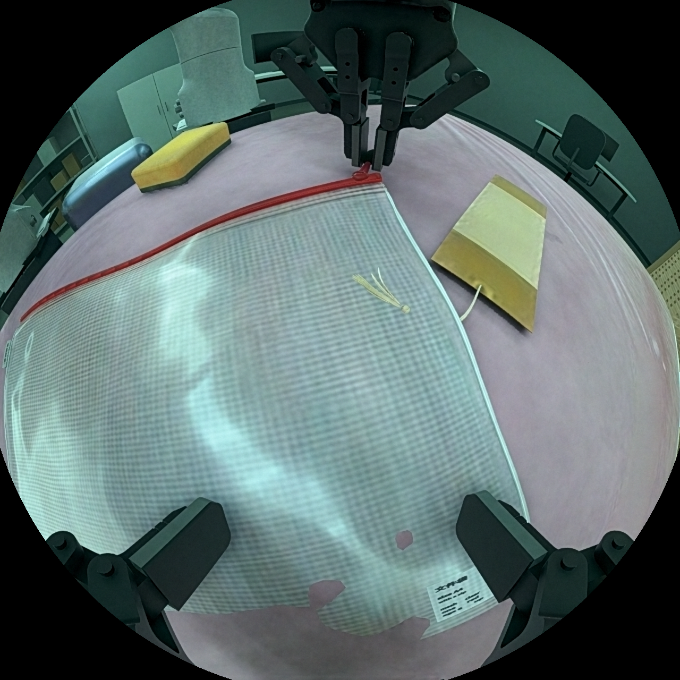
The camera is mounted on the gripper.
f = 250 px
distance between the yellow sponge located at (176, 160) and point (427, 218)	8.7 inches
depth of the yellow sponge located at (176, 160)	5.7 inches
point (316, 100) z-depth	4.0 inches
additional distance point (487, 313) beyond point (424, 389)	0.8 inches
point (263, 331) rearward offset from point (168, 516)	2.0 inches
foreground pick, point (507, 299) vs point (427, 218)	point (507, 299)
